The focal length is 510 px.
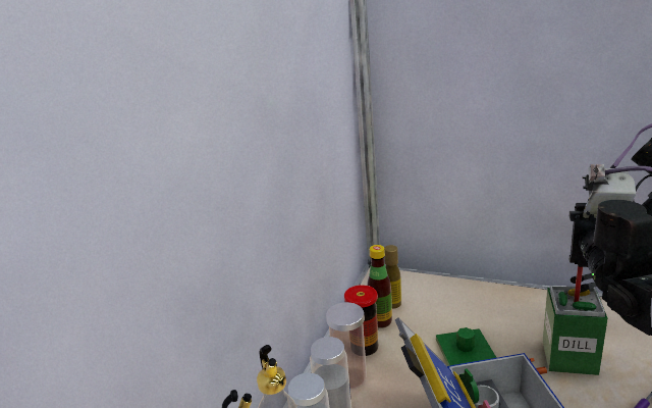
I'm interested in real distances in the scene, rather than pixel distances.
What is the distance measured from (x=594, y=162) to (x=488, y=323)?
0.42 meters

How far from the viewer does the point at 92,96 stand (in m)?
0.51

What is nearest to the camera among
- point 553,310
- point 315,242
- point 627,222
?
point 627,222

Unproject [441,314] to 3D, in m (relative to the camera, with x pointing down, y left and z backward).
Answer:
(0.248, -0.259, -1.148)

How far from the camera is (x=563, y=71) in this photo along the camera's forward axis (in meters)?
1.07

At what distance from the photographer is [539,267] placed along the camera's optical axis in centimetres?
127.2

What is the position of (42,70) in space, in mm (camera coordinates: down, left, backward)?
(-119, 253, -457)

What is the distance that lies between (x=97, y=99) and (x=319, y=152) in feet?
1.91

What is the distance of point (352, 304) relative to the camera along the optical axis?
955 millimetres

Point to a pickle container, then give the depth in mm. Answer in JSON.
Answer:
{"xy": [577, 347], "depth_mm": 930}

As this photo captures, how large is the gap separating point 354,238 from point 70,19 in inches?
36.19

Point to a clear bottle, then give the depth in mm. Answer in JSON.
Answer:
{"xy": [274, 386], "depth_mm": 651}

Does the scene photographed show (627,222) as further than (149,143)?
Yes

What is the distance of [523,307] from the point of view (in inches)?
45.09

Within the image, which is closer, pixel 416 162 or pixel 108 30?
pixel 108 30

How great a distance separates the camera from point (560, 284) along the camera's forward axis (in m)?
1.27

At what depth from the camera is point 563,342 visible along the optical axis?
93.1 centimetres

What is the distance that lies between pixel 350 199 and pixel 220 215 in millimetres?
567

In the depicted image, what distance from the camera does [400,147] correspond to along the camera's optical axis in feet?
4.18
